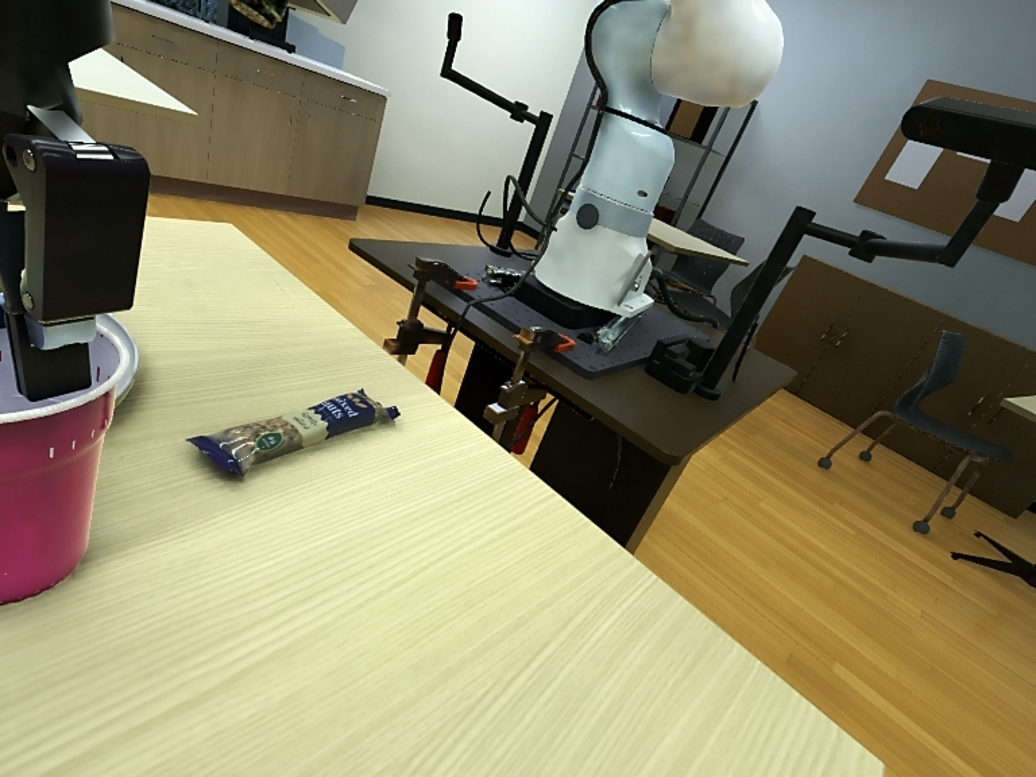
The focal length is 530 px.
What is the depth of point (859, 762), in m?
0.331
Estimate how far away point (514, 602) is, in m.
0.347
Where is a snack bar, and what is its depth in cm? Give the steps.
Pixel: (320, 418)
Edge pixels: (210, 458), (395, 406)
Span in pixels = sqrt((395 - 210)**2 + (458 - 406)**2) = 192 px
Actual span ~ 15.6 cm
Depth = focal length * actual span / span in pixels = 530 * 15.6 / 192 = 43.1 cm
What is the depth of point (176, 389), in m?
0.413
